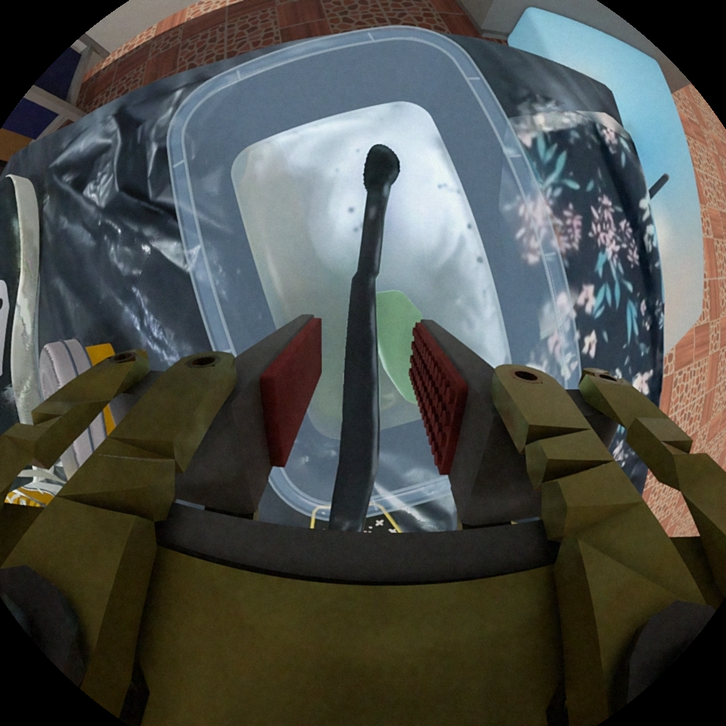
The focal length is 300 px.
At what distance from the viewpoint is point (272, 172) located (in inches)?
5.11

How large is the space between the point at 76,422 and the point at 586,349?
0.215 meters

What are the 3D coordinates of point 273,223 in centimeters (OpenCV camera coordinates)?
(-4.6, -7.1, 13.6)

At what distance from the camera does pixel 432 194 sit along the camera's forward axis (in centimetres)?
13.2

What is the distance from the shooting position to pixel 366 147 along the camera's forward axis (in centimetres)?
12.7

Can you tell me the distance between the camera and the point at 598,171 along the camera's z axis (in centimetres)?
11.4

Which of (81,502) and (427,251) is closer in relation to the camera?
(81,502)

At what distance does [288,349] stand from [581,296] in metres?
0.173

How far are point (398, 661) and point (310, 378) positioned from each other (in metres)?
0.081

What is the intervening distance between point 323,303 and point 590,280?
0.161m

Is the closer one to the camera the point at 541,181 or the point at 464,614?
the point at 464,614

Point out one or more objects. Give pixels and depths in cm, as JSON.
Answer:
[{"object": "black brush", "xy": [354, 497], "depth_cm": 10.3}]

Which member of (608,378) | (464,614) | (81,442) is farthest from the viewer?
(81,442)

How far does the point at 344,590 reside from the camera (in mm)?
16

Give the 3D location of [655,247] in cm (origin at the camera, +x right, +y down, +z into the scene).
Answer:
(20.5, -8.1, 12.4)

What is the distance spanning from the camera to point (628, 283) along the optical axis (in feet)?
0.458

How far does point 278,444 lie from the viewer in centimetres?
5.7

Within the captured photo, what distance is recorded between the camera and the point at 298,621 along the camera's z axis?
1.3cm
